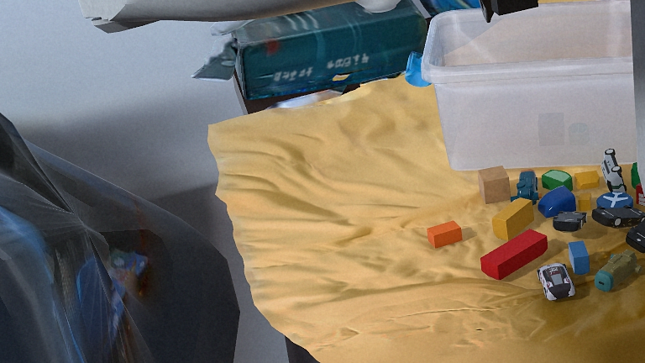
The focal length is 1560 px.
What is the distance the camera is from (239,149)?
75.69 inches

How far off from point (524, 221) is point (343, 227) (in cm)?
20.6

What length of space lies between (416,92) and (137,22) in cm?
81.8

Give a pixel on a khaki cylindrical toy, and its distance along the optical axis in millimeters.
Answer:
[618, 268], 1571 millimeters

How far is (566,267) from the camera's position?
1604 millimetres

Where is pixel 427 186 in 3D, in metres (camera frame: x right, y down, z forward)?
(0.123, 0.006, 1.823)

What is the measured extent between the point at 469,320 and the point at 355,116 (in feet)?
1.581

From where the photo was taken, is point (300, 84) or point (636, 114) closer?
point (636, 114)

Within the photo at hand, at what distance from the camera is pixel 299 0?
106.8 cm

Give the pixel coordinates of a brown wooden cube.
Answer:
(500, 186)

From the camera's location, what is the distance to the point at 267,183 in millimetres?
1845

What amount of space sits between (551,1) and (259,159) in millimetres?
473

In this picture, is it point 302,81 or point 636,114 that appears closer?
point 636,114

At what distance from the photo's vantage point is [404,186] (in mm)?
1829

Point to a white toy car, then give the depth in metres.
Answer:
(553, 289), 1.560 metres

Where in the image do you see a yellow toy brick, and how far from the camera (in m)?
(518, 213), 1.691 m

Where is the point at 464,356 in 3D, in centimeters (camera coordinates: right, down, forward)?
(13.8, 16.9, 150.3)

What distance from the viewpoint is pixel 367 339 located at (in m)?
1.553

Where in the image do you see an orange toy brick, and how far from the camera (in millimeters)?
(447, 238), 1691 millimeters

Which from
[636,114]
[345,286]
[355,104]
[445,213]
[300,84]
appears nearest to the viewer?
[636,114]

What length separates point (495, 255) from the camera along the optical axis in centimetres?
162.0

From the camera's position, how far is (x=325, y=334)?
1.570 metres

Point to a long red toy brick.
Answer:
[520,245]
